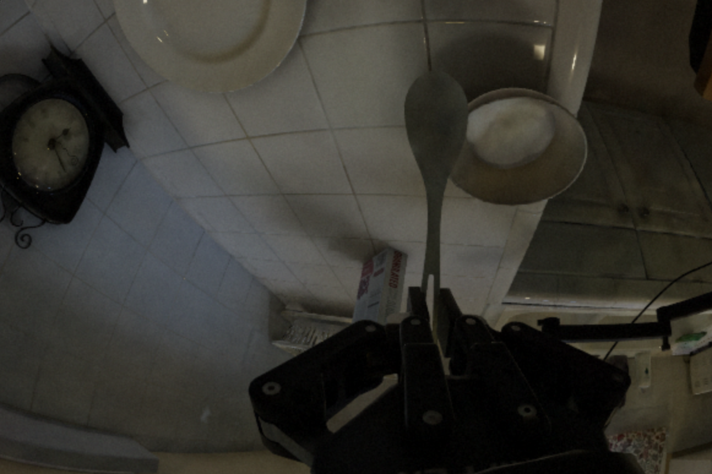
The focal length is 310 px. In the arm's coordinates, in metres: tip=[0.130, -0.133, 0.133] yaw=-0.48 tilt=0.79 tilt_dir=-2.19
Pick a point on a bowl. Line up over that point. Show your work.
Bowl: at (569, 143)
Spot straight below the gripper: (443, 101)
Gap right in the image: about 0.116 m
Gap up in the image: about 0.012 m (as if seen from straight overhead; perspective puts the point's pixel below the landing spot)
Image right, in the arm's axes = (cos(yaw), sin(yaw)) = (cos(-0.48), sin(-0.48)) = (0.887, -0.462)
Image up, in the arm's axes = (-sin(yaw), cos(yaw)) = (0.462, 0.887)
Move = gap right * image right + gap up * image up = 0.116 * (0.887, -0.462) + 0.012 * (0.462, 0.887) = (0.108, -0.043) m
New position = tip + move = (0.130, -0.133) + (0.108, -0.043) = (0.238, -0.176) m
Distance to move = sqrt(0.108^2 + (-0.043)^2) = 0.116 m
Lined up before the move (within 0.02 m)? 0.116 >= 0.02, so no
